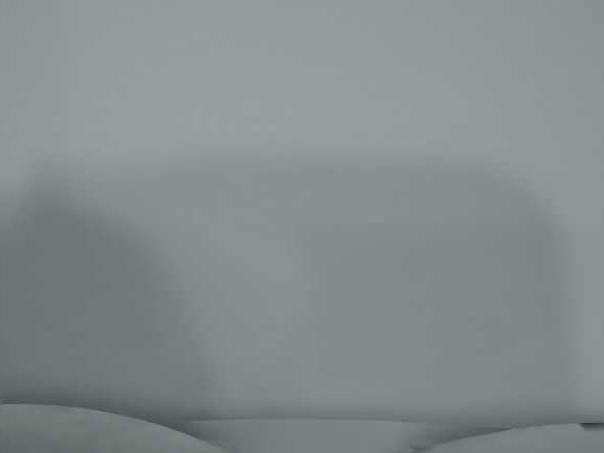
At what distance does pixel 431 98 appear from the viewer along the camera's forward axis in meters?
0.14

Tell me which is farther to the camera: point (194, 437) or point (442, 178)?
point (442, 178)

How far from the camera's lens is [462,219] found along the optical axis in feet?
0.42

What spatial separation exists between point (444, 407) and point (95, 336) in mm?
39

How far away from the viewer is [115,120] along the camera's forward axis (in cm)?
13.1

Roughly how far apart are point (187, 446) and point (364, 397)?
0.074 ft

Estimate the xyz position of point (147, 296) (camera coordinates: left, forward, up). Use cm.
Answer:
(1.7, 12.3, -0.8)

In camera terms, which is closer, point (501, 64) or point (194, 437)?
point (194, 437)

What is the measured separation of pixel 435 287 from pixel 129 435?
41 mm

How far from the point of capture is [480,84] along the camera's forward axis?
0.445 ft

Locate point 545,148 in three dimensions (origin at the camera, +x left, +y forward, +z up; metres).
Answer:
(-0.029, 0.133, 0.009)

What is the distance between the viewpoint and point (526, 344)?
0.405 ft

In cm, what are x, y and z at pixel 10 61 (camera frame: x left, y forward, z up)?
(3.5, 13.3, 2.0)

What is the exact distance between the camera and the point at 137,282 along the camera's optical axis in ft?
0.41

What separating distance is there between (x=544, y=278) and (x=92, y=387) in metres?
0.05

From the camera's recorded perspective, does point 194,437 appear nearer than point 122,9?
Yes

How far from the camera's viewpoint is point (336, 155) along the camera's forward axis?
5.15 inches

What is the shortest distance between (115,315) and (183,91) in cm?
2.9

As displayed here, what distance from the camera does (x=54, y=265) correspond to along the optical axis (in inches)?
4.86

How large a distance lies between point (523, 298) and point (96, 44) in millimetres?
59

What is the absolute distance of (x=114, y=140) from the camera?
0.13m
